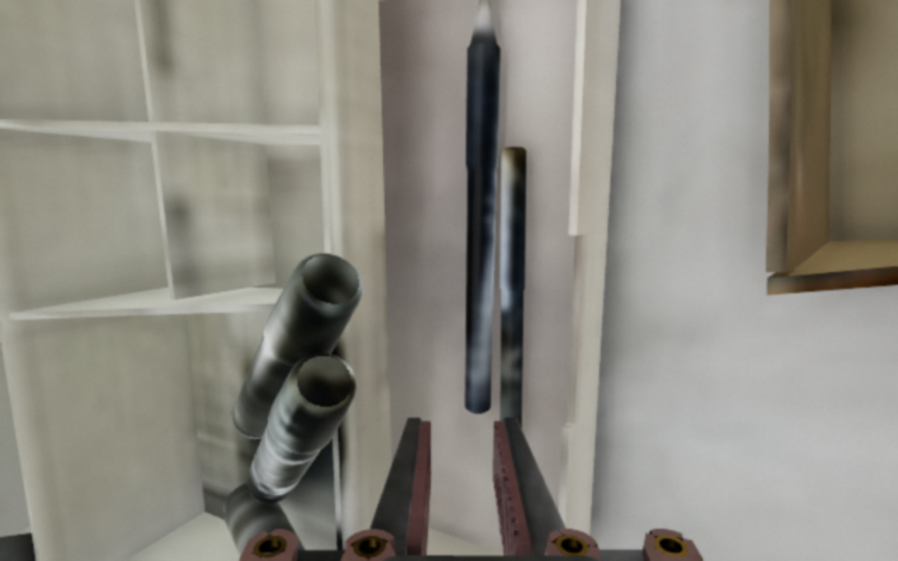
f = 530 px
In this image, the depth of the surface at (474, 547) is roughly 21.0 cm.
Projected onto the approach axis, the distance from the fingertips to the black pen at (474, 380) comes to 2.8 cm.
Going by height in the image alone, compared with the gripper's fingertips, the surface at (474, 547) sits lower.
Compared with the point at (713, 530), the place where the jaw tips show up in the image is higher.
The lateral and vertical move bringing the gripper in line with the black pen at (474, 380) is 0.5 cm to the right and 1.2 cm up.
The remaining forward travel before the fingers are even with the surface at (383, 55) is 5.6 cm.
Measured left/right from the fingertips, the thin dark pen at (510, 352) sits 1.7 cm to the right.
